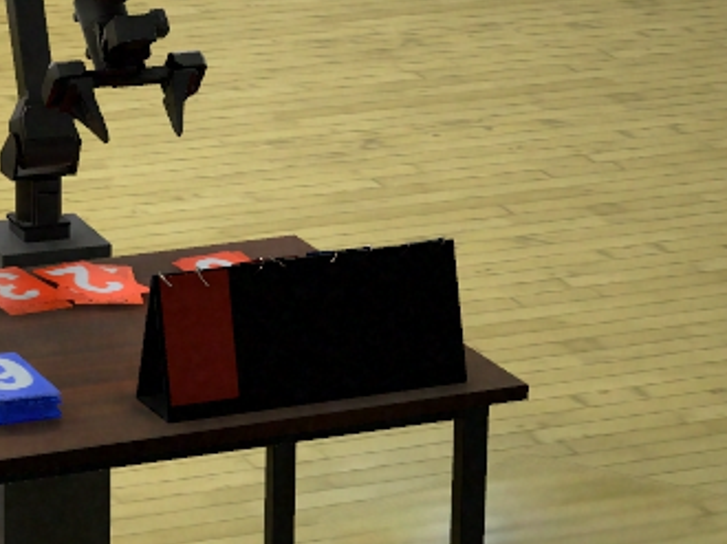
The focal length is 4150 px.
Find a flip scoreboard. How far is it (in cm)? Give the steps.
Location: (388, 305)
Edges: (141, 351), (460, 306)
Apparent size = √((460 − 141)² + (351 − 306)²) = 322 px
Actual size ≈ 36.3 cm
Distance = focal length × actual size / apparent size = 4150 × 36.3 / 322 = 467.8 cm
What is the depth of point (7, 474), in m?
4.353
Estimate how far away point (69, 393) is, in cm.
454.3
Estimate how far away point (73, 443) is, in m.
4.390
